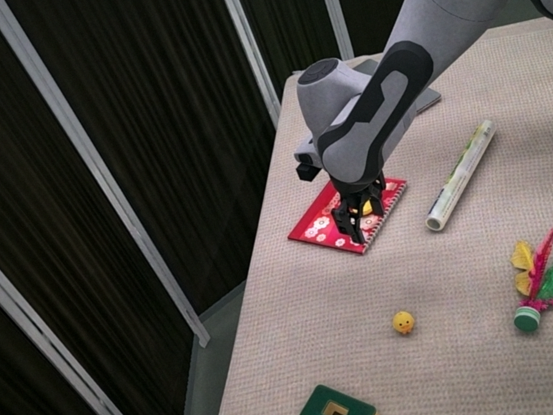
Q: Measure how far pixel (461, 6) and the yellow duck at (400, 319) are from each other.
A. 566 mm
B. 1072 mm
A: A
Q: Estimate the camera's range to the colourful feather shuttlecock at (526, 324).
A. 1077 mm
B. 1769 mm
C. 2907 mm
D. 655 mm
A: A
Q: If you measured straight from pixel (223, 16) to the colourful feather shuttlecock at (526, 324) with a ruler, what would you get?
A. 688 mm
B. 1193 mm
C. 397 mm
D. 229 mm
A: B
Q: How far back from the lens is the yellow duck at (400, 319)?
A. 314 mm
B. 1147 mm
C. 2192 mm
D. 600 mm
A: B
Q: Give me the range from the camera to pixel (223, 16).
A. 1865 mm
B. 3468 mm
A: A
